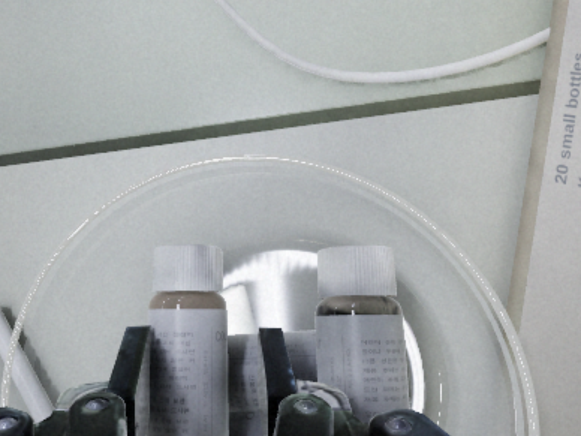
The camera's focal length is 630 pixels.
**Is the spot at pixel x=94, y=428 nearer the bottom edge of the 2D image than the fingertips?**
Yes.

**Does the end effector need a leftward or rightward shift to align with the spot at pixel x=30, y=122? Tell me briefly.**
Left.

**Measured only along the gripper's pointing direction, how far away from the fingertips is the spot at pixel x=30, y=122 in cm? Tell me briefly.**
About 9.0 centimetres.

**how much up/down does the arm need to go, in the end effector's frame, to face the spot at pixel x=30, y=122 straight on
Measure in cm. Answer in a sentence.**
The spot at pixel x=30, y=122 is 5.6 centimetres up.

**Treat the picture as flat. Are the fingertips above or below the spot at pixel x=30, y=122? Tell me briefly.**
The fingertips appear below the spot at pixel x=30, y=122 in the picture.

